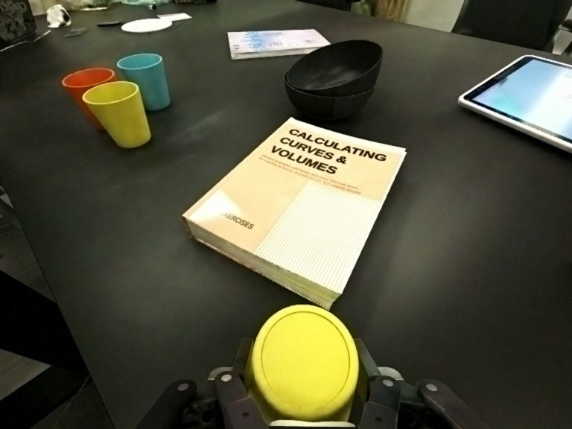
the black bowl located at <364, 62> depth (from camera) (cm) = 50.8
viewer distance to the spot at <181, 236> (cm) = 32.3
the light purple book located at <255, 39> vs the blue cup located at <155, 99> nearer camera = blue cup
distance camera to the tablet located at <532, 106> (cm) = 45.8
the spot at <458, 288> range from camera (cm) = 27.5
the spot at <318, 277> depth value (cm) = 23.9
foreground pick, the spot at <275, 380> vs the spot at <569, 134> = spot at <275, 380>
